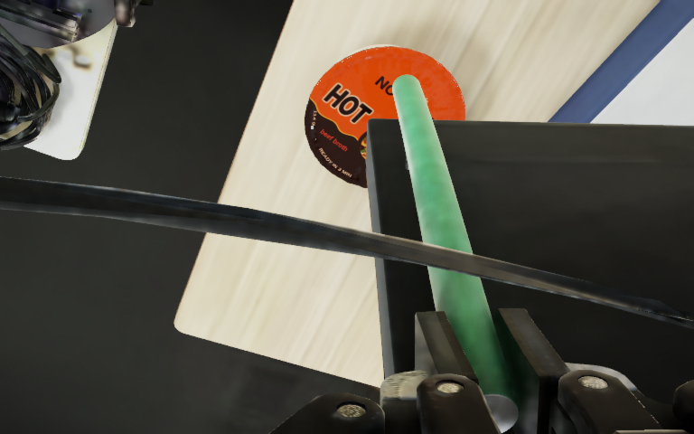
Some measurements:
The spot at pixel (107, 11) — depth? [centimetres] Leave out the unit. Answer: 65.9
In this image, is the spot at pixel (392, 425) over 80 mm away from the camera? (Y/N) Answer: Y
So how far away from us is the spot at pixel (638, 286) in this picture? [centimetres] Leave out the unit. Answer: 22.8
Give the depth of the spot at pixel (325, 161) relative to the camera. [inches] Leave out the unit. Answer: 24.8
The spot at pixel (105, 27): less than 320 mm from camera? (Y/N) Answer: N
